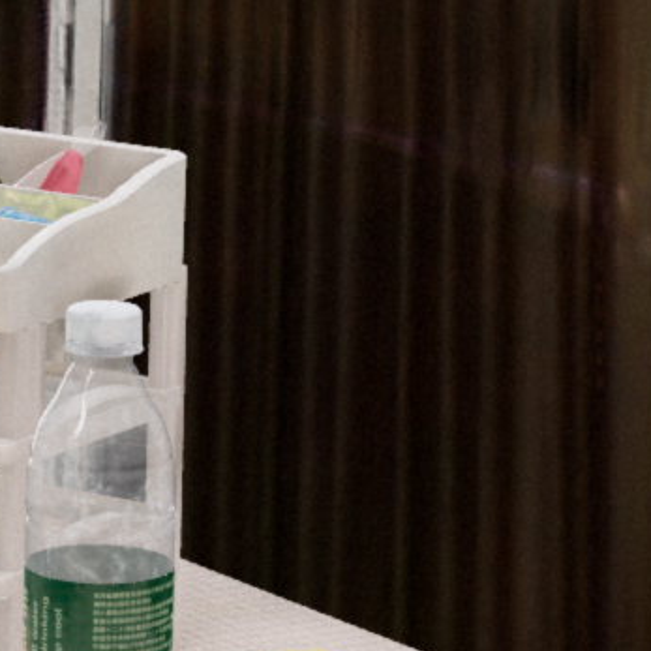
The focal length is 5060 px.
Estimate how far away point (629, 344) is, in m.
2.860
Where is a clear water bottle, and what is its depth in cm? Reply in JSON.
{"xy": [102, 603], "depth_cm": 207.8}
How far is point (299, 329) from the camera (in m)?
3.030
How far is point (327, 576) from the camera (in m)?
3.057
